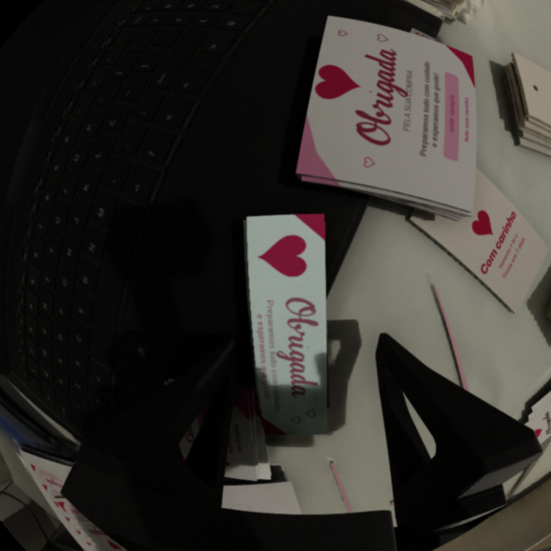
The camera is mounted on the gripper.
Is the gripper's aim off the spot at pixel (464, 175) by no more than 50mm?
No
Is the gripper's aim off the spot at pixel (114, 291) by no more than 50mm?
No
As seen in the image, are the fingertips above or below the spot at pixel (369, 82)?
Below
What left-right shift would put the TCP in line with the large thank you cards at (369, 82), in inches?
Right 1.0in
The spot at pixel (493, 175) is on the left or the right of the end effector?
Right
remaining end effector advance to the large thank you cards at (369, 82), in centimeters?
3.0cm
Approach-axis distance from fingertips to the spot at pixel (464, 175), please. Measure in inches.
0.6in
